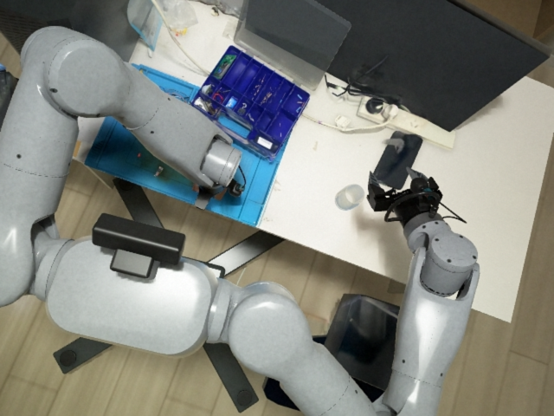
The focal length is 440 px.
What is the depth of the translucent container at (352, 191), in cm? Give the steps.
Real size ≈ 5.8 cm
Opposite edges: (343, 187), (355, 207)
Size in pixels = √((355 − 343)² + (207 − 187)²) = 23 px
Distance = focal length × real size / size in pixels = 440 × 5.8 / 23 = 111.0 cm
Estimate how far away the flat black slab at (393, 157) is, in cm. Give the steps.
Real size ≈ 9.0 cm
Opposite edges: (382, 153), (412, 166)
Size in pixels = √((412 − 382)² + (166 − 153)²) = 33 px
Distance = focal length × real size / size in pixels = 440 × 9.0 / 33 = 120.0 cm
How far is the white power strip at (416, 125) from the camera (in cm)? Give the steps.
Real size ≈ 28.3 cm
Opposite edges: (361, 103), (454, 141)
Size in pixels = √((454 − 361)² + (141 − 103)²) = 100 px
Distance = focal length × real size / size in pixels = 440 × 28.3 / 100 = 124.5 cm
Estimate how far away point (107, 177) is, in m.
1.76
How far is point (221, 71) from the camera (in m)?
1.10
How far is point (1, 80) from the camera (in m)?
1.34
